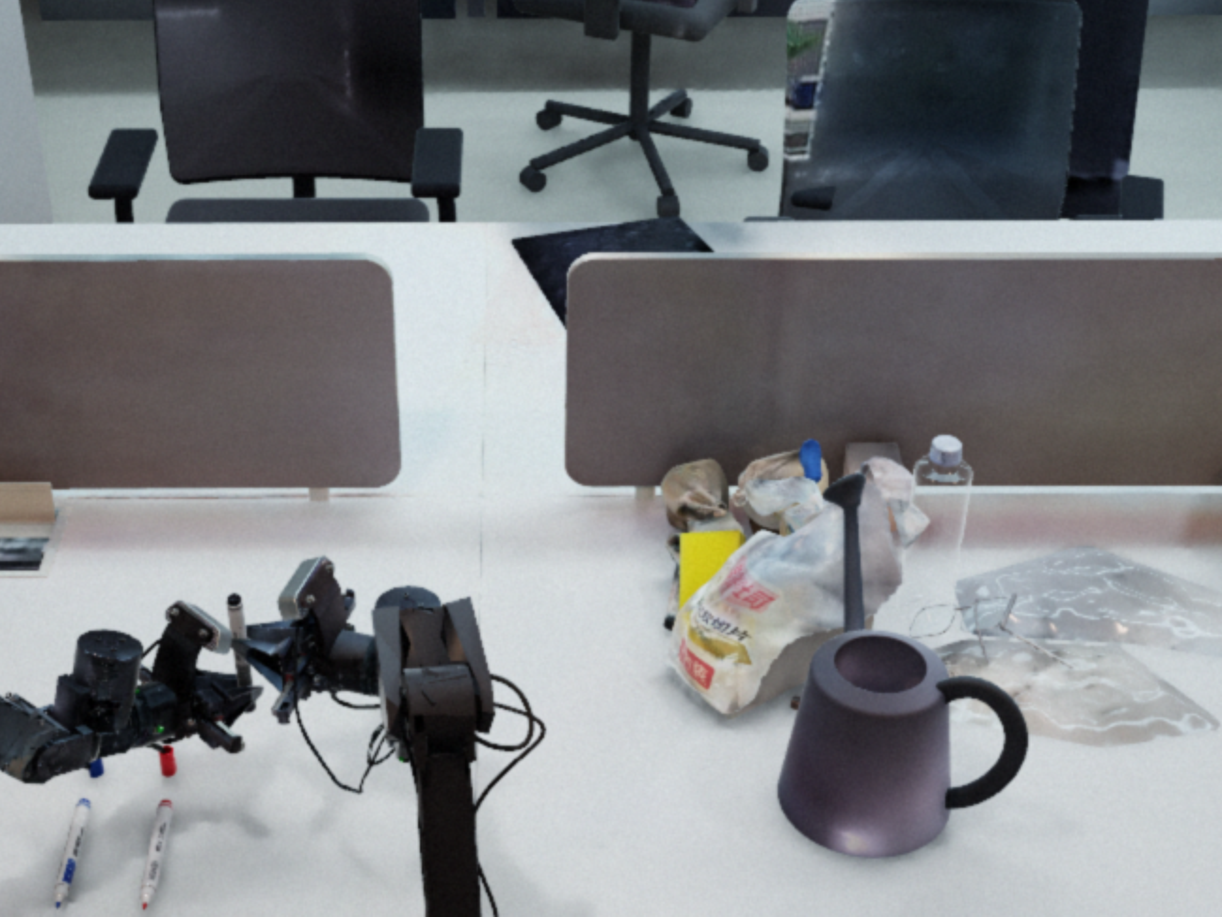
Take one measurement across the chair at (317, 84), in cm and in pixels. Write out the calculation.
True size ≈ 48.3 cm
Edges: (158, 86), (423, 83)
Size in the image = √((423 − 158)² + (86 − 83)²) = 265 px
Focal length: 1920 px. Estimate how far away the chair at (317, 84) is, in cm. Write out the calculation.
Depth = focal length × true size / size in the image = 1920 × 48.3 / 265 = 349.9 cm
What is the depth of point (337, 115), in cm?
355.3
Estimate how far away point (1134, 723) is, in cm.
200.8
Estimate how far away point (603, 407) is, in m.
2.281
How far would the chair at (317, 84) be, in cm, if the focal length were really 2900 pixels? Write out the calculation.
Depth = focal length × true size / size in the image = 2900 × 48.3 / 265 = 528.6 cm
